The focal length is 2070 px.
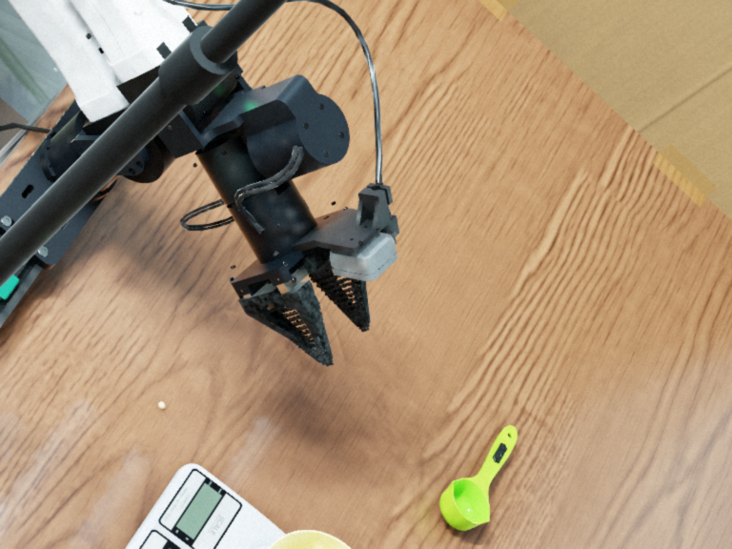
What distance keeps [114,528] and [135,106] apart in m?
0.51

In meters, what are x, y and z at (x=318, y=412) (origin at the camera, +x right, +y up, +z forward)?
(-0.043, -0.124, 1.866)

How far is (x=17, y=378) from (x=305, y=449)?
0.28 m

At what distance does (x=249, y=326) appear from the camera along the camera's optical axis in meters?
1.86

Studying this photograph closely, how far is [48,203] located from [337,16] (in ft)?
2.40

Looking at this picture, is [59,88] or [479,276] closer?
[479,276]

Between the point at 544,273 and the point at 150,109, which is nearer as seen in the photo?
the point at 150,109

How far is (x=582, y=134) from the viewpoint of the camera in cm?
221.0

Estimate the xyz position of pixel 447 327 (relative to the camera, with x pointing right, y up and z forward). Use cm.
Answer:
(7.9, -5.1, 199.3)

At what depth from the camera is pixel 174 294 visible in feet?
5.99

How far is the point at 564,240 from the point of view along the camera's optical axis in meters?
2.13

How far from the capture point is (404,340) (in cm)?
195.6

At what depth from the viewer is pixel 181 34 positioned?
1.62 m

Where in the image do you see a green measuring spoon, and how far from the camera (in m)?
[468,512], 1.914 m

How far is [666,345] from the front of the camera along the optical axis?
7.077 feet

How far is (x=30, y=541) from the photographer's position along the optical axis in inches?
65.01

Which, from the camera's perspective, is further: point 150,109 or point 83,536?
point 83,536

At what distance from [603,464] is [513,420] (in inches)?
4.45
